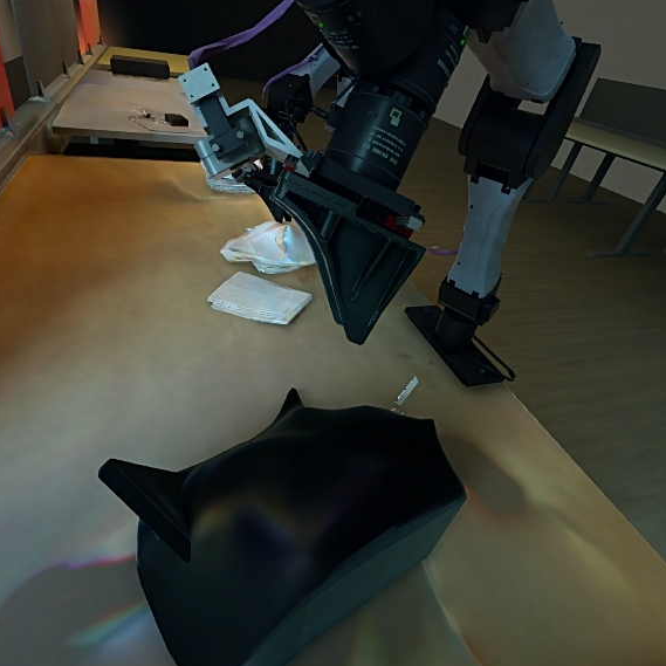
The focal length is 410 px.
> Please tell me whether pixel (144, 432) or pixel (184, 329) is farther from the camera. Reply in plain English.
Pixel (184, 329) sits farther back.
> Between the folded towel near (242, 295) and pixel (268, 162), what's the distance? Reply in plain English.
321 millimetres or so.
> What's the distance to the folded towel near (242, 295) from the camera position? Reply in plain English.
Around 757 millimetres.
